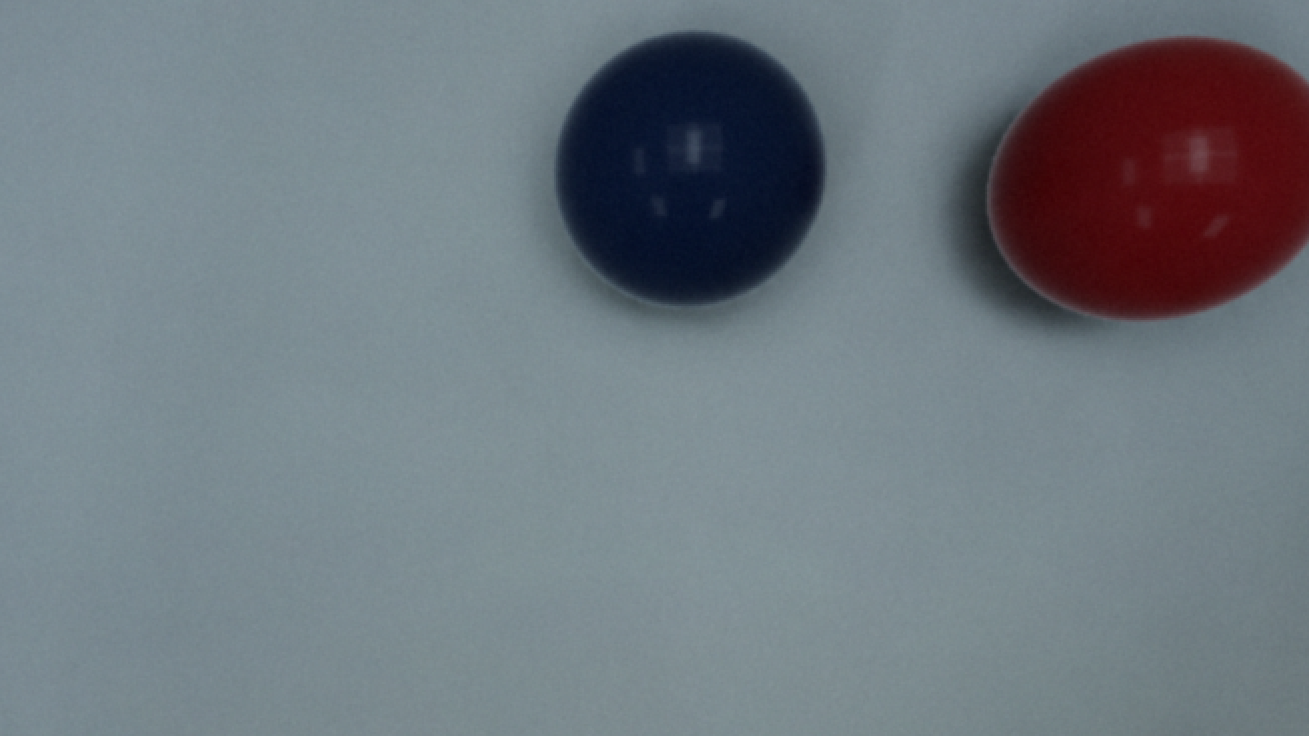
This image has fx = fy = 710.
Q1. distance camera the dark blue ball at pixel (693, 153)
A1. Around 7.4 centimeters

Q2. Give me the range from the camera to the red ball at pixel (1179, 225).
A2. Around 7.5 centimeters

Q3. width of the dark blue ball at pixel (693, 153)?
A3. Around 3.1 centimeters

